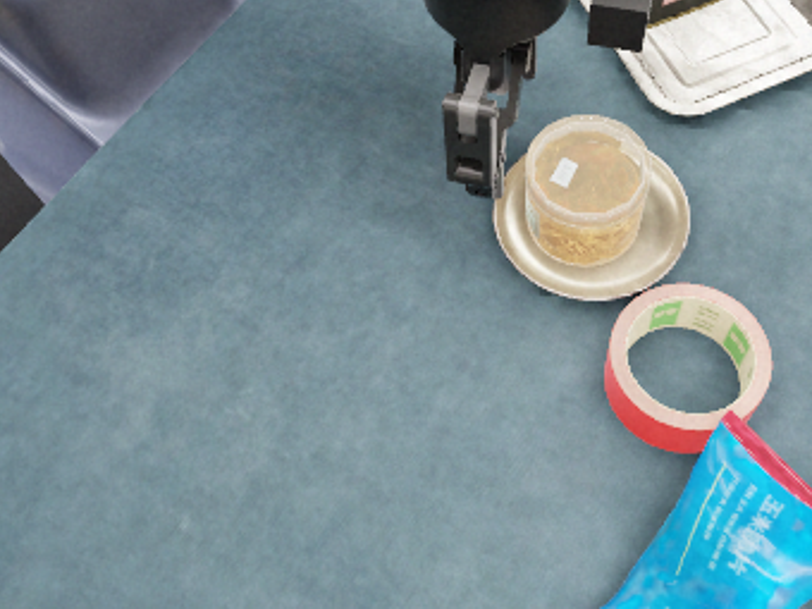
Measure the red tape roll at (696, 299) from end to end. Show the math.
Real size ≈ 10.7 cm
Endpoints: (647, 443), (722, 293)
Size in pixels = √((722 − 647)² + (443 − 293)²) = 168 px
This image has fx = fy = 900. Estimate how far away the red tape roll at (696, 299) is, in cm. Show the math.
Distance from the camera = focal length × real size ÷ size in pixels = 900 × 10.7 ÷ 168 = 57.3 cm
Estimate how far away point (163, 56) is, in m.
0.918
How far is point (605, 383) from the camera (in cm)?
59.1
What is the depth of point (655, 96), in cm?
68.9
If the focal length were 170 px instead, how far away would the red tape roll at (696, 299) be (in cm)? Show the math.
Distance from the camera = focal length × real size ÷ size in pixels = 170 × 10.7 ÷ 168 = 10.8 cm
